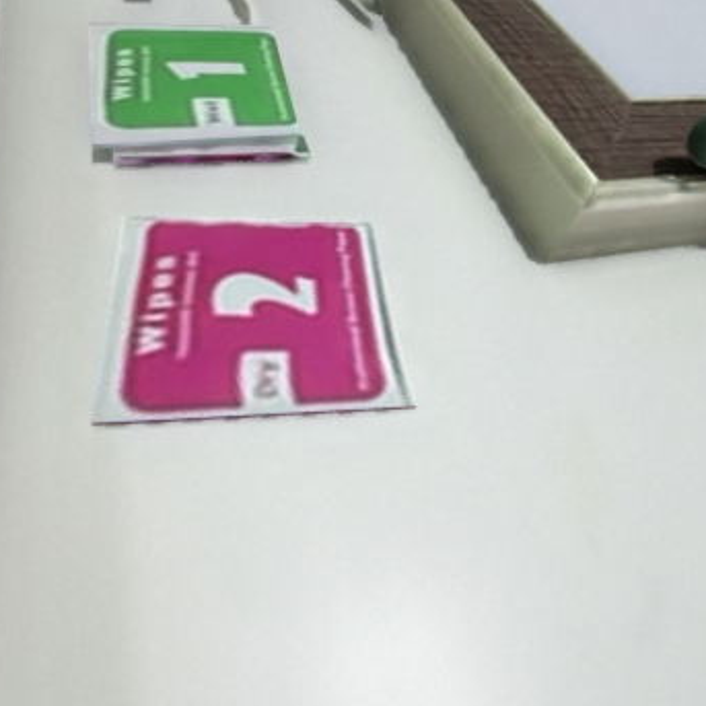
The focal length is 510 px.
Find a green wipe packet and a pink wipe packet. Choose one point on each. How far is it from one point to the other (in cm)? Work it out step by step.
Green wipe packet: at (204, 71), depth: about 10.5 cm
Pink wipe packet: at (200, 357), depth: about 7.1 cm
Gap across the image: about 6.0 cm
Depth gap = 10.5 - 7.1 = 3.4 cm
Distance = sqrt(gap across the image^2 + depth gap^2) = sqrt(6.0^2 + 3.4^2) = 6.9 cm
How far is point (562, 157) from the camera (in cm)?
8.5
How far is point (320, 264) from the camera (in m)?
0.08
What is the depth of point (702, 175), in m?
0.09
